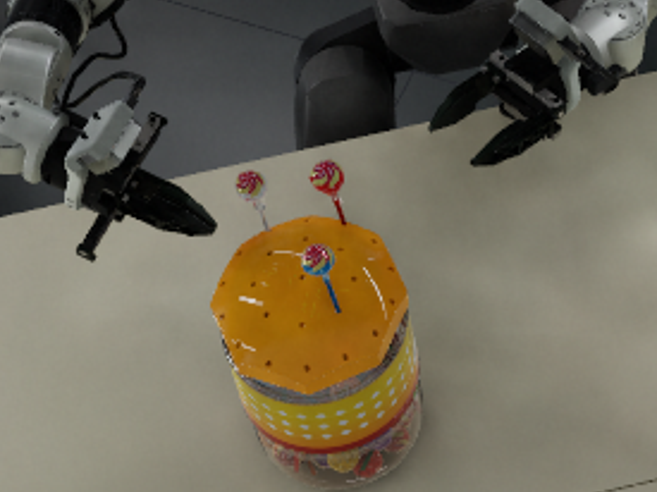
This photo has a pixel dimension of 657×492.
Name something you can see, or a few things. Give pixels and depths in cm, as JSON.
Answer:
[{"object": "jar", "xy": [314, 440], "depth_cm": 207.2}]

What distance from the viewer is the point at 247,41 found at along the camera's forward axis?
3.46 meters

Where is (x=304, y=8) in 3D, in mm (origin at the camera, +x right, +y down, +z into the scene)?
(-32, -314, 3475)

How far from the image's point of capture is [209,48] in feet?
11.35

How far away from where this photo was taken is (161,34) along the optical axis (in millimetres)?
3484

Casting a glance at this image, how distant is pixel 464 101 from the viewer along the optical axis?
2089mm

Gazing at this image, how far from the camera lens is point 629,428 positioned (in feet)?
7.06

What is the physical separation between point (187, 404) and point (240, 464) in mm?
76

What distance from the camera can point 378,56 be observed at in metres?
2.51

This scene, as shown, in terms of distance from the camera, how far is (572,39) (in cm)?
205.3

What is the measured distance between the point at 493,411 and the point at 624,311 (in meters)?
0.14

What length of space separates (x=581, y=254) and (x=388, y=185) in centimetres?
18.8

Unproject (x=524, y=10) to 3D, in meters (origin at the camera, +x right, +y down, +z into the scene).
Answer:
(0.153, -0.184, 2.046)

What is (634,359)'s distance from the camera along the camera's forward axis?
2.19 meters
